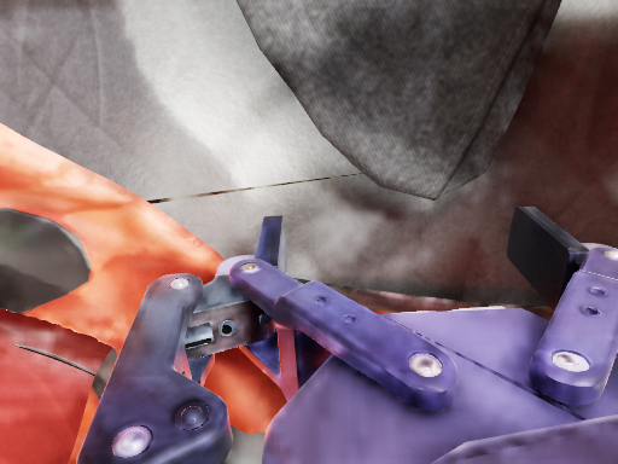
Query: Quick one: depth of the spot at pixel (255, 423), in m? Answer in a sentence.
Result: The z-distance from the camera to the spot at pixel (255, 423) is 0.130 m.
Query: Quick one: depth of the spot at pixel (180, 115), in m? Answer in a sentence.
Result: The z-distance from the camera to the spot at pixel (180, 115) is 0.172 m.
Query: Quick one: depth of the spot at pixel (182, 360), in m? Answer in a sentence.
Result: The z-distance from the camera to the spot at pixel (182, 360) is 0.092 m.
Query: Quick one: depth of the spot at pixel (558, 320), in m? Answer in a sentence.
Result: The z-distance from the camera to the spot at pixel (558, 320) is 0.084 m.
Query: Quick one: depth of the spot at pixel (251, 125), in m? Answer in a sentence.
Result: The z-distance from the camera to the spot at pixel (251, 125) is 0.174 m.
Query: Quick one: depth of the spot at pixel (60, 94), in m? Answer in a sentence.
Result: The z-distance from the camera to the spot at pixel (60, 94) is 0.172 m.
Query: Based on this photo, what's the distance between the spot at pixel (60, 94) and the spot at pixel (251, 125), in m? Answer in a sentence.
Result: A string stretched from the spot at pixel (60, 94) to the spot at pixel (251, 125) would measure 0.079 m.
